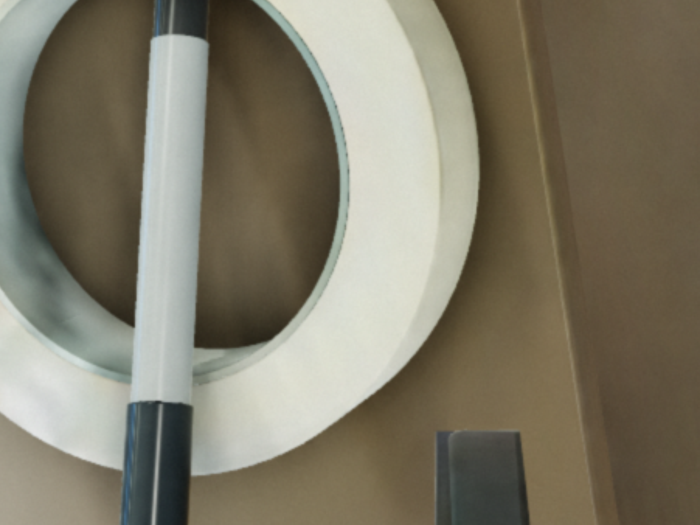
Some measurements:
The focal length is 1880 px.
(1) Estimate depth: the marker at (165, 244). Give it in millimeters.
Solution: about 341mm
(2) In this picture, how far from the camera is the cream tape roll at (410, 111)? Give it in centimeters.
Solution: about 32cm
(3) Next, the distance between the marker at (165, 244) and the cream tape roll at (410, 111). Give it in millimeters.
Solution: about 52mm
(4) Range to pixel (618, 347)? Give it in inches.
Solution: about 19in
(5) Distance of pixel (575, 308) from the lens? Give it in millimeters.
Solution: about 352mm
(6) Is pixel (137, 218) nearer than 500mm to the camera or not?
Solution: yes
